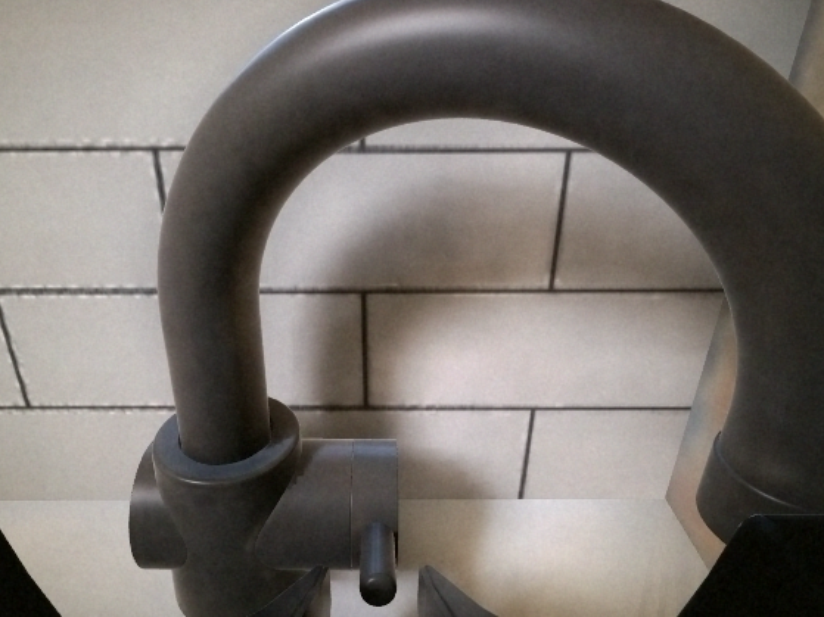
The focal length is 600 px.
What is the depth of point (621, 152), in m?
0.079
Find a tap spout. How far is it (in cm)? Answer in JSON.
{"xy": [748, 168], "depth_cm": 7.2}
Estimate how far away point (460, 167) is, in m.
0.142
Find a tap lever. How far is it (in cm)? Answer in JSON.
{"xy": [383, 523], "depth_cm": 13.5}
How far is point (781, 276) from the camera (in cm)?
7.6
